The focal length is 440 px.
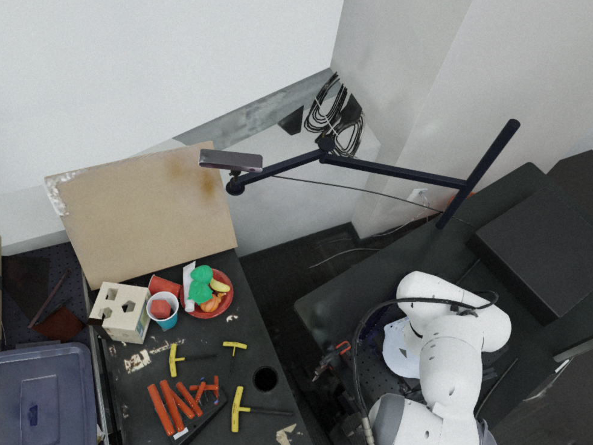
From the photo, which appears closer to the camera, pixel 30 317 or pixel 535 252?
pixel 30 317

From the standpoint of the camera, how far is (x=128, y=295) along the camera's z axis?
1.364m

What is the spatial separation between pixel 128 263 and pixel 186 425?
0.556 m

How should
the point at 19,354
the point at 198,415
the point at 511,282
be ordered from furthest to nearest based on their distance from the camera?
the point at 511,282 > the point at 19,354 > the point at 198,415

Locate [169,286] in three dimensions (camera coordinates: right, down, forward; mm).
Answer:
(-427, 215, 1475)

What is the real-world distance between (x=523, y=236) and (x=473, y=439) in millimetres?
977

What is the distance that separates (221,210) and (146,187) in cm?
26.1

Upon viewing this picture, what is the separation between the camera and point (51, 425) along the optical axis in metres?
1.161

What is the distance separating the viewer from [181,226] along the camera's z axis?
150.5 cm

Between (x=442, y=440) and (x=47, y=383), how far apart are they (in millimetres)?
1064

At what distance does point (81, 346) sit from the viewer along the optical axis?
4.271 feet

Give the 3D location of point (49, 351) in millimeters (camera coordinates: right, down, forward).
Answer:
(-709, 370, 1262)

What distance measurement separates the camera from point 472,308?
0.927 meters

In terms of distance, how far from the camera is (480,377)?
2.479ft

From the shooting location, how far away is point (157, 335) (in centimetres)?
144.8

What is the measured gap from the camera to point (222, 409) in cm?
135.1

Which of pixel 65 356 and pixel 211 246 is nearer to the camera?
pixel 65 356
